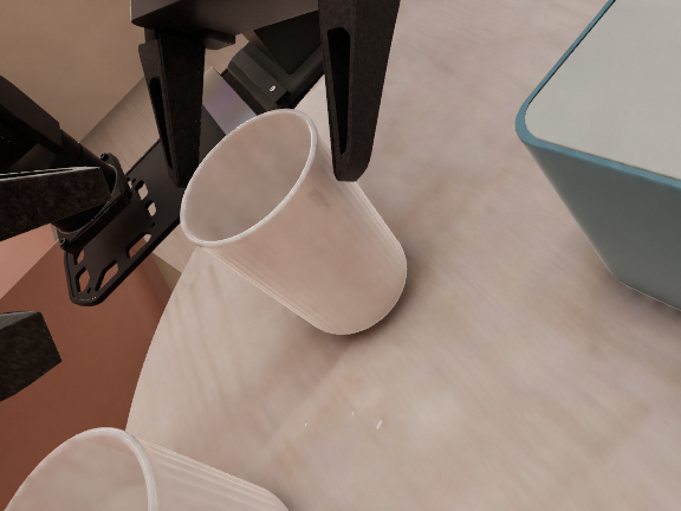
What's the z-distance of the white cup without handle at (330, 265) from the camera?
0.237 m, roughly.
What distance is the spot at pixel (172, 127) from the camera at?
About 0.263 m from the camera.
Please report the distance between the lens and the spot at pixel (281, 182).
Approximately 0.281 m.
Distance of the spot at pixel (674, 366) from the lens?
About 0.204 m from the camera.
